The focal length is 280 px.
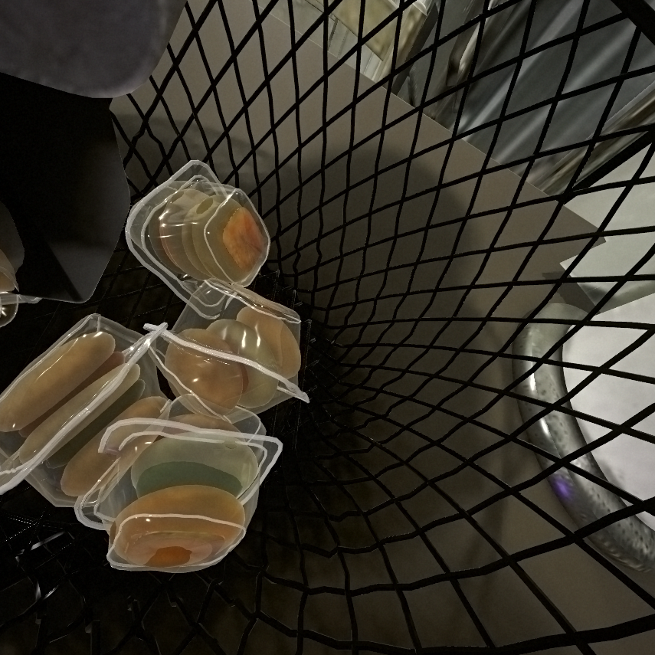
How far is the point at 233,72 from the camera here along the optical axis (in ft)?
0.590

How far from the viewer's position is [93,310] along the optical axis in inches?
3.73

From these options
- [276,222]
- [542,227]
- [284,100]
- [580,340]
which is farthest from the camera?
[542,227]

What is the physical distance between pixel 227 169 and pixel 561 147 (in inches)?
5.25

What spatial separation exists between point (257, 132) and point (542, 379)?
0.215m

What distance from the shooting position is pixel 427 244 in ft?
0.622

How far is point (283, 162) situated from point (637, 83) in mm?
510

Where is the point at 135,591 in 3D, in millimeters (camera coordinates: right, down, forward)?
(-49, 69, 69)

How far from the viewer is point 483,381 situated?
155 mm

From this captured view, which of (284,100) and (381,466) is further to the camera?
(284,100)

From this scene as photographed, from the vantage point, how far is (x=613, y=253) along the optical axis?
0.199m

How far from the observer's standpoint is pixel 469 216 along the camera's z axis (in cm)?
7.9

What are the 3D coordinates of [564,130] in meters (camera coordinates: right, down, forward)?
(0.344, -0.276, 0.410)

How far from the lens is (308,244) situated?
0.115 meters

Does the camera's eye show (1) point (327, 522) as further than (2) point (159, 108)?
No

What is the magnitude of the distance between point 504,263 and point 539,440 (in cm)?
14.0

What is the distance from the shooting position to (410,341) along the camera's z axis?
0.477ft
